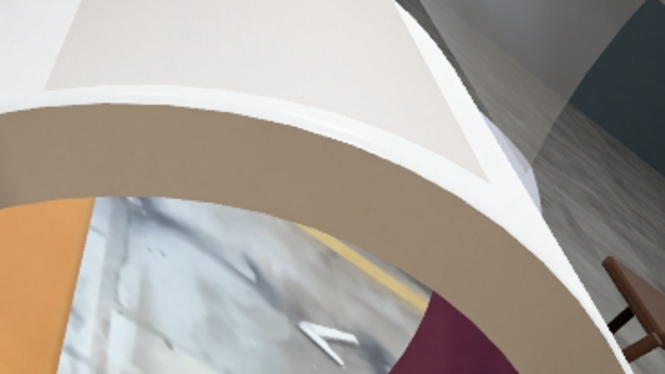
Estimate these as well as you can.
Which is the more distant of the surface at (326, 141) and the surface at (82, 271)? The surface at (82, 271) sits farther back.
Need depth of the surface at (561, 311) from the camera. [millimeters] Maybe 99 millimetres.
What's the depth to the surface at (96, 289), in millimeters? About 2005 millimetres.
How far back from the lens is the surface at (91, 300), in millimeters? It's 1962 millimetres away.
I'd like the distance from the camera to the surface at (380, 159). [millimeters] I'd say 92 millimetres.
